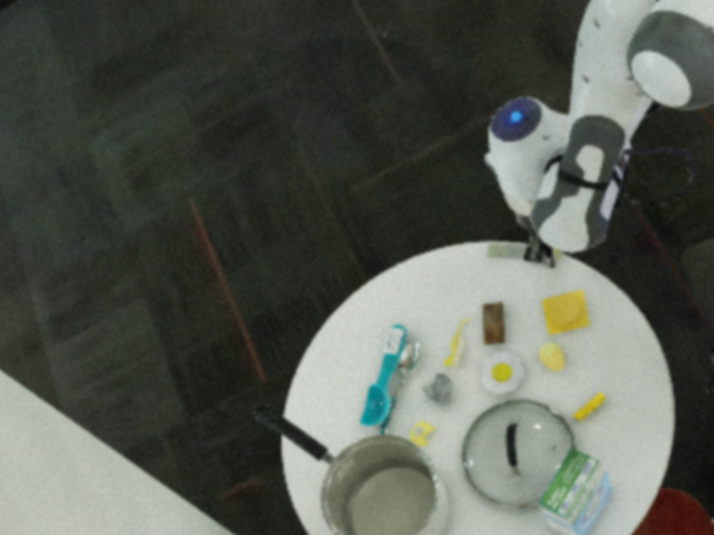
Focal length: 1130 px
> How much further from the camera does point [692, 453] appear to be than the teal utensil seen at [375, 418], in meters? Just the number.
0.56
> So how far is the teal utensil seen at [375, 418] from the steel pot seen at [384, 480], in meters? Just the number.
0.10
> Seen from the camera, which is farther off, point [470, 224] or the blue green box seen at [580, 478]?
point [470, 224]
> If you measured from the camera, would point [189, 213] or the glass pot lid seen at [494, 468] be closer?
glass pot lid seen at [494, 468]
